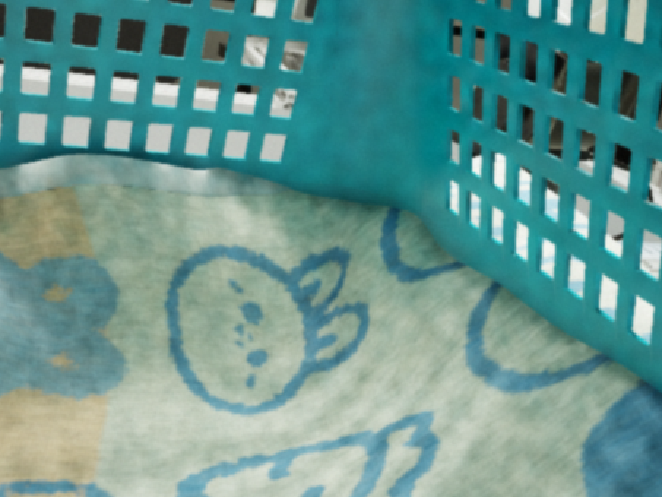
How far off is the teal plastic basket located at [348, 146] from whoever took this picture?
It's 25.2 cm away.
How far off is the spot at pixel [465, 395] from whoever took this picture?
It's 19.5 cm away.
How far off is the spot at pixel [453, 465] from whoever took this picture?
It's 17.8 cm away.
